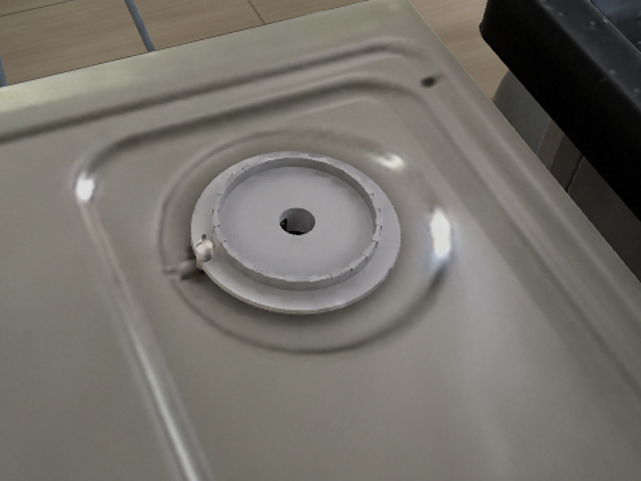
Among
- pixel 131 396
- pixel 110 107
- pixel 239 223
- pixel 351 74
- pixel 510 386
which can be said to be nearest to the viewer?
pixel 131 396

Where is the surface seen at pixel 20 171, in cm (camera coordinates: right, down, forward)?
(-12.0, -2.8, 36.6)

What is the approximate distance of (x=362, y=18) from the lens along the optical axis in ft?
1.446

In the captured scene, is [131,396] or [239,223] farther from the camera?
[239,223]

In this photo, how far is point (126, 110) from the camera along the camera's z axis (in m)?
0.390

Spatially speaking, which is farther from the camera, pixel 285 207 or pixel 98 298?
pixel 285 207

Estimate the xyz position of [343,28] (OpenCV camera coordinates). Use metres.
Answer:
(0.011, -0.100, 0.434)

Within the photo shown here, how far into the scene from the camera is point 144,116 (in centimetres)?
39.1

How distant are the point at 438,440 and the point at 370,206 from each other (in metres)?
0.099

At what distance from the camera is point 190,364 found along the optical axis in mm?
323

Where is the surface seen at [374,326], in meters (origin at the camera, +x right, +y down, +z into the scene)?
(0.020, 0.032, 0.342)

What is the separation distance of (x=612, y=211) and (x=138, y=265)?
253 mm

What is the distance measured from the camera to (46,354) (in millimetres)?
315

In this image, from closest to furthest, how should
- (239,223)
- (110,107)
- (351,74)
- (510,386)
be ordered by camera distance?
(510,386) → (239,223) → (110,107) → (351,74)

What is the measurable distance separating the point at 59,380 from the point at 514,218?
18.7 centimetres

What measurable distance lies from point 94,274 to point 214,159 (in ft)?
0.258

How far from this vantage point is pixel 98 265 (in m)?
0.341

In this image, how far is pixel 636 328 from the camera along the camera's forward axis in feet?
1.120

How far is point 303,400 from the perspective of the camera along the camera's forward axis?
31.8 cm

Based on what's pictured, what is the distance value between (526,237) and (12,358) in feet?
0.655

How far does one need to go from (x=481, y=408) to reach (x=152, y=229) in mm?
142

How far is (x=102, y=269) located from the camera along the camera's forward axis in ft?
1.118

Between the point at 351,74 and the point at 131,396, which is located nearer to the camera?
the point at 131,396
